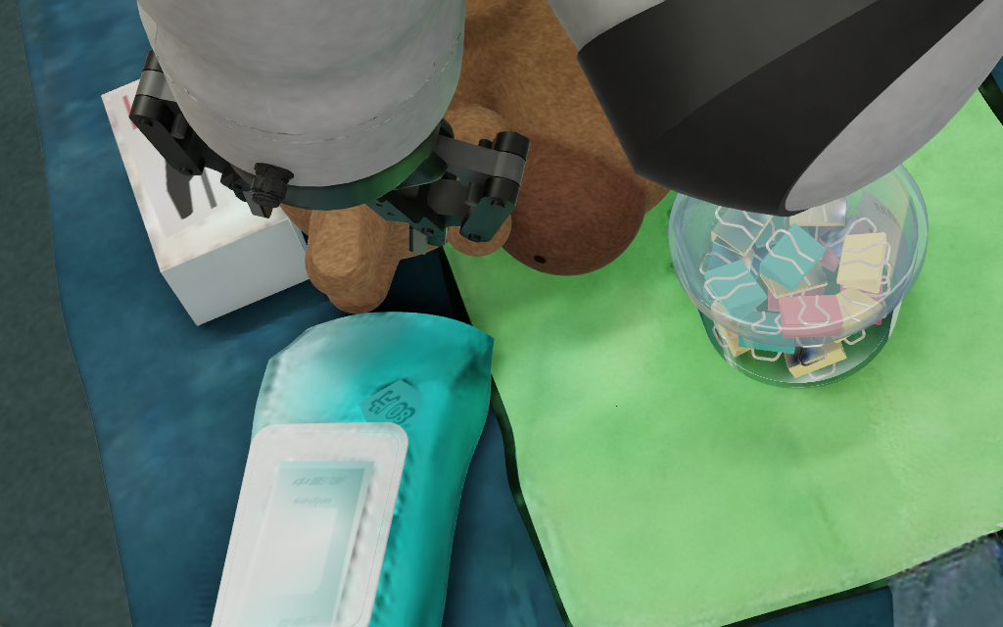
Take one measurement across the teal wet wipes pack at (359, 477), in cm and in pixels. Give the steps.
Actual size ≈ 9.8 cm
Opposite edges: (247, 455), (460, 498)
Size in pixels = √((460 − 247)² + (498 − 455)²) = 217 px
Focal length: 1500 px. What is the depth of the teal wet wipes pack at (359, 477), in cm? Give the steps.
Distance from the camera = focal length × actual size / size in pixels = 1500 × 9.8 / 217 = 67.7 cm
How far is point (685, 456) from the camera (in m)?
0.681
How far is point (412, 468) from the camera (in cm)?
66.9
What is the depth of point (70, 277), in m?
0.807
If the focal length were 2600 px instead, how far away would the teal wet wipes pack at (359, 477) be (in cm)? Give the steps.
Distance from the camera = focal length × actual size / size in pixels = 2600 × 9.8 / 217 = 117.4 cm
